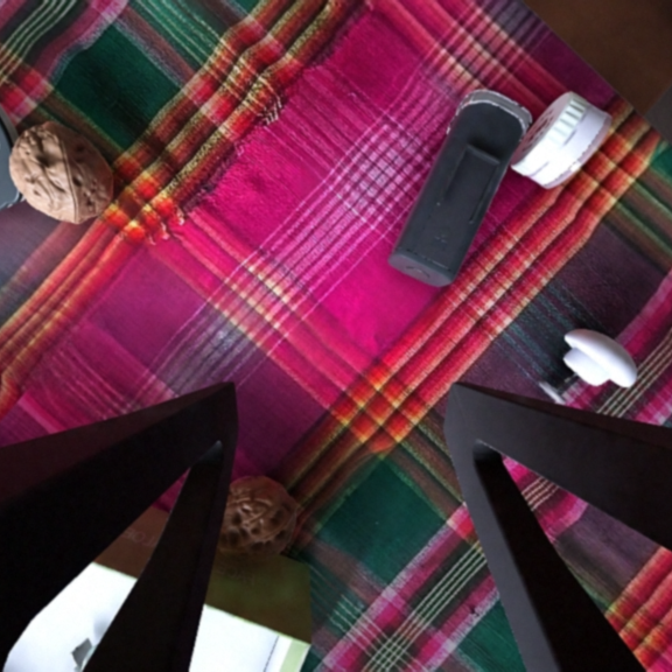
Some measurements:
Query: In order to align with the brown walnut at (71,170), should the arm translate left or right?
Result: left
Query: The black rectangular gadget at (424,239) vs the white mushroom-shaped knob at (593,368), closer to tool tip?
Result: black rectangular gadget
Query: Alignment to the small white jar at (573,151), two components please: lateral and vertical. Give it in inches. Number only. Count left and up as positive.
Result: [-3.3, 2.4]
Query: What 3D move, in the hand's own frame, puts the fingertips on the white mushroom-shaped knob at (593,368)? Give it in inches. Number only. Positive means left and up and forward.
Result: [-3.9, -0.5, 1.8]
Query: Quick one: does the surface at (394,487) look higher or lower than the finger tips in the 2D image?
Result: lower
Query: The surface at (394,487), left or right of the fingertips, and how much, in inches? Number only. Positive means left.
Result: -1.1
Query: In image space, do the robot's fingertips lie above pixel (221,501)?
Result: yes
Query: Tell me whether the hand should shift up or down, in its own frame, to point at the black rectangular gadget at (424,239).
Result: up
